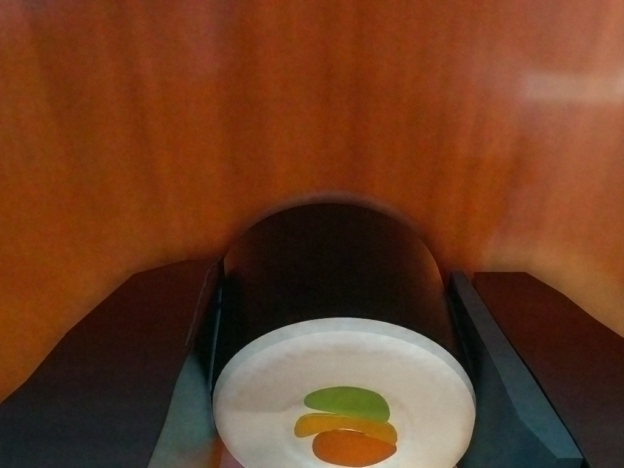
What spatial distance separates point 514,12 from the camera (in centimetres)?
6.9

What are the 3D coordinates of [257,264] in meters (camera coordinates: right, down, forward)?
(-0.008, 0.004, 0.075)

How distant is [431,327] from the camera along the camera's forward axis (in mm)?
64

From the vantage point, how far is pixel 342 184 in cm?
8.2

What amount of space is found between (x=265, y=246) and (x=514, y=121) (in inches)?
1.54

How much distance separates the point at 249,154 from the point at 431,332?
3.6 cm

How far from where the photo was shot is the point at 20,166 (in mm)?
81

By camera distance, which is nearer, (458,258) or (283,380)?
(283,380)

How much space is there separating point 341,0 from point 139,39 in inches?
1.05

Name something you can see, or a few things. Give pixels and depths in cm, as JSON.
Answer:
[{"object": "small short cylinder", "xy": [354, 331], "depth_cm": 6.1}]

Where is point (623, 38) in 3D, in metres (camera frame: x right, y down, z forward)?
(0.041, -0.025, 0.070)

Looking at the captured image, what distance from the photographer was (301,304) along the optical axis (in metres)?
0.064

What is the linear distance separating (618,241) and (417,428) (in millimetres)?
47

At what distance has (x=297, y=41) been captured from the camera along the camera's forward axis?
71 millimetres

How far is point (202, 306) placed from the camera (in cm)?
6.7

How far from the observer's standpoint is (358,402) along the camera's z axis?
2.60 inches

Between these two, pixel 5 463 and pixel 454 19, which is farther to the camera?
pixel 454 19
